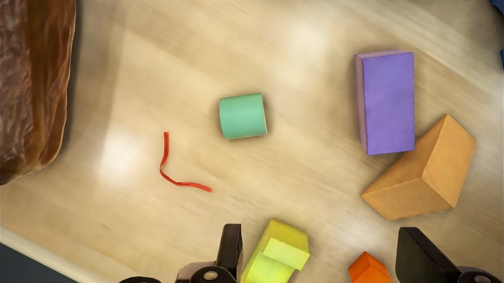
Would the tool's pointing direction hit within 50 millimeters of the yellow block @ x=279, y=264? No.
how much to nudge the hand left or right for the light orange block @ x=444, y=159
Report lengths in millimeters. Right 126 millimeters.
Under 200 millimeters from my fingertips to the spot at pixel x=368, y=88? Yes.
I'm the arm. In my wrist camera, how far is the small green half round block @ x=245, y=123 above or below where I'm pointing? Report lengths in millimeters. Up 21 millimeters.
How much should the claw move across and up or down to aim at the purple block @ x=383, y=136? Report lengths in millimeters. Right 75 millimeters, up 15 millimeters.
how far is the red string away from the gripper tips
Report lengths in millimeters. 217 millimeters.
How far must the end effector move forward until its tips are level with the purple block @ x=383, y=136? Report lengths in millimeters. 143 millimeters.
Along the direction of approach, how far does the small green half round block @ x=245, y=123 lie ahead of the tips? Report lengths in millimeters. 169 millimeters.
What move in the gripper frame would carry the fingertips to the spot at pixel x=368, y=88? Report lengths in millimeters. Right 60 millimeters, up 52 millimeters, forward 142 millimeters.
